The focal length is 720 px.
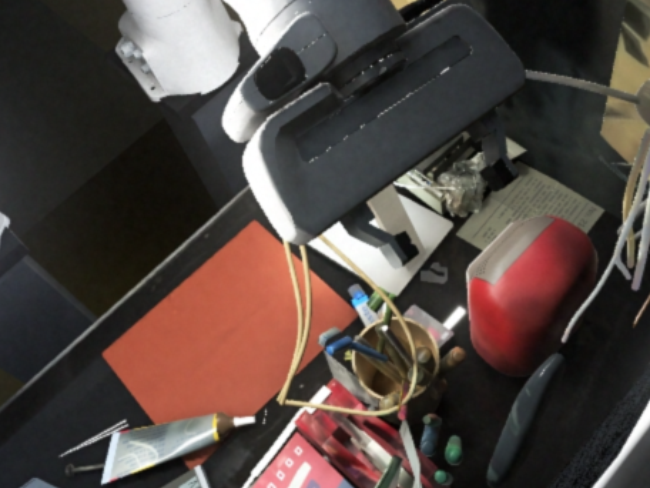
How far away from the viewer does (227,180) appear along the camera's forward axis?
1.233m

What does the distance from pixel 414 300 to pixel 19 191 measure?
163.8 centimetres

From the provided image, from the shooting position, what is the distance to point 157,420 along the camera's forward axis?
0.856 metres

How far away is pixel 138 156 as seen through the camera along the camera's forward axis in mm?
2119

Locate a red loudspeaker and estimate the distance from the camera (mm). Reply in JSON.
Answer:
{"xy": [518, 290], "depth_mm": 663}

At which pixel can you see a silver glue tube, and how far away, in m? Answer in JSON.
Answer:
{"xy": [213, 427], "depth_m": 0.806}

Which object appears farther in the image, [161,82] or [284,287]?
[161,82]

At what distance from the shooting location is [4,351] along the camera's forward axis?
1.090m

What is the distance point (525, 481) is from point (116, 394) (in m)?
0.488

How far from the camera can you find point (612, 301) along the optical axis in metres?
0.821

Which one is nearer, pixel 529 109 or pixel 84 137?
pixel 529 109

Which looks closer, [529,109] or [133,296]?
[529,109]

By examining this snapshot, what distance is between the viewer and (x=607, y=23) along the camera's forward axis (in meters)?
0.665

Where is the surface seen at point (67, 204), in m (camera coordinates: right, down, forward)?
(-0.738, -0.112, 2.078)

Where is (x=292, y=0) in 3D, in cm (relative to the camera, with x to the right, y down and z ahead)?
(-1.9, -14.3, 42.4)

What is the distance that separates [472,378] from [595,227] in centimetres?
24.4

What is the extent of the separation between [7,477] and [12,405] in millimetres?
89

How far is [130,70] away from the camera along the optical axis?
1.141m

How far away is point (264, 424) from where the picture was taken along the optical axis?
2.721 ft
